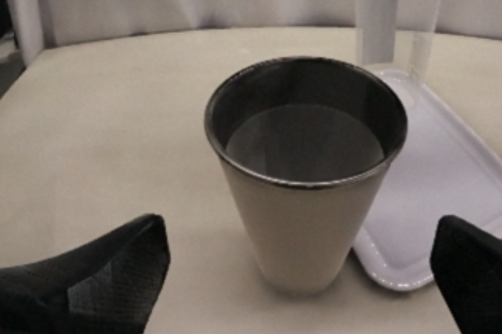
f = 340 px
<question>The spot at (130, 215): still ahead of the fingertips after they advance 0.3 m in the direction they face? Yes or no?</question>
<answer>No</answer>
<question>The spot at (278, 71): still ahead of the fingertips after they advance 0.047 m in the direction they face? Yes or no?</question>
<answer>Yes</answer>
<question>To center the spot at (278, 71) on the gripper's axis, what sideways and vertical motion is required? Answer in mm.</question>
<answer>10 left, 52 up</answer>
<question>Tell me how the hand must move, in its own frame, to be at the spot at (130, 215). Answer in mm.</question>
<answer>145 left, 72 down, 146 forward</answer>
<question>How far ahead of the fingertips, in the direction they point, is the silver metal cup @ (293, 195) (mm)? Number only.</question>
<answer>12</answer>
